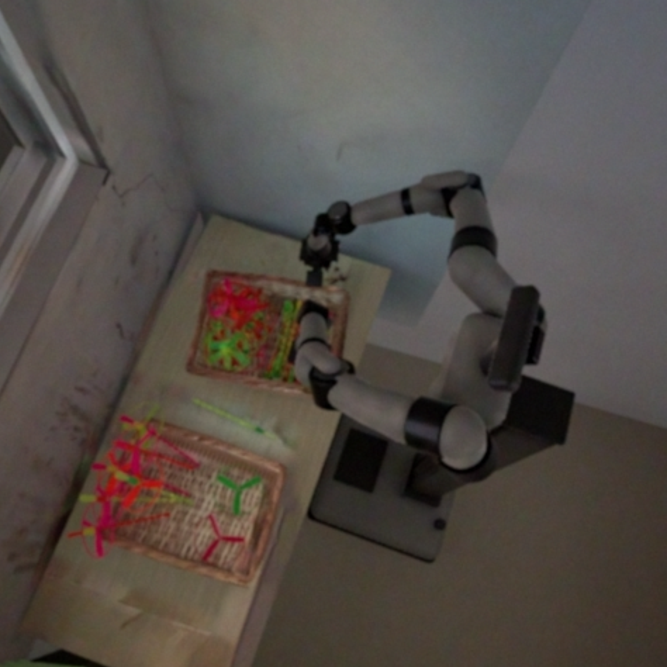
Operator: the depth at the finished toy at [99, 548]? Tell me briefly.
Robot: Close to 1.32 metres.
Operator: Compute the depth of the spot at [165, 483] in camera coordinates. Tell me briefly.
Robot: 1.48 metres or so.
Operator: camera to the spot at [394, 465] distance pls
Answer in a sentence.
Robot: I'd estimate 2.07 metres.
